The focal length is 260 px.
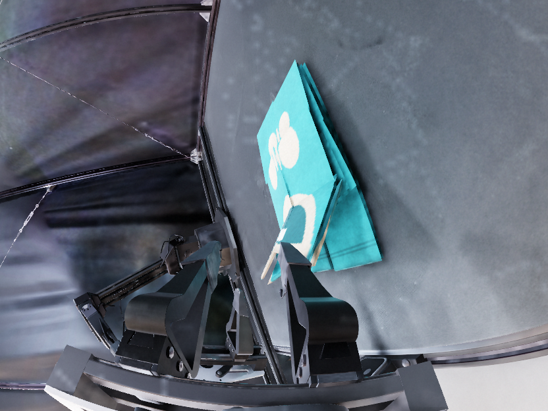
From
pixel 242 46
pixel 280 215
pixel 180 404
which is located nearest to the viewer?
pixel 180 404

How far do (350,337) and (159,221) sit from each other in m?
0.863

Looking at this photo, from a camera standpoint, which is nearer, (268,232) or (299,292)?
(299,292)

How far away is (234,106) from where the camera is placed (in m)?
0.494

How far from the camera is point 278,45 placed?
0.291 metres

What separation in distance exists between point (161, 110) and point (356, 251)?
2.476 feet

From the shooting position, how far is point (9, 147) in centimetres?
51.9

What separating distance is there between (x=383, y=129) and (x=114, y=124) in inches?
32.23

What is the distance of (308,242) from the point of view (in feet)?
0.585

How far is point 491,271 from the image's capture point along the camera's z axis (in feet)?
0.372

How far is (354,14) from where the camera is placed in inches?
6.61

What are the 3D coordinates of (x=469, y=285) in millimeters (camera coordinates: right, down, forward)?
(129, 53, 129)

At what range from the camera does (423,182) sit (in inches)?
6.16

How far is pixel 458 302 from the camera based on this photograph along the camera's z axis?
5.41 inches

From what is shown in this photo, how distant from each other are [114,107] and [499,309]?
2.949 ft

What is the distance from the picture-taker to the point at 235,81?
46.5 centimetres

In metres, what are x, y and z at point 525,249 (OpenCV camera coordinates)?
(0.139, 0.025, 0.092)

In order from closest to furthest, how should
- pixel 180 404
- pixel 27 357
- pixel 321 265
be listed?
pixel 180 404
pixel 321 265
pixel 27 357

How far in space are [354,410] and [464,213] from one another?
0.127 metres

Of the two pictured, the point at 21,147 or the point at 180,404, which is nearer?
the point at 180,404

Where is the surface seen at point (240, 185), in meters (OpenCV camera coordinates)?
(-0.074, -0.044, 0.555)

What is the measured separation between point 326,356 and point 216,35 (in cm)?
68.4

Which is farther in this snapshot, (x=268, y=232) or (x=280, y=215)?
(x=268, y=232)
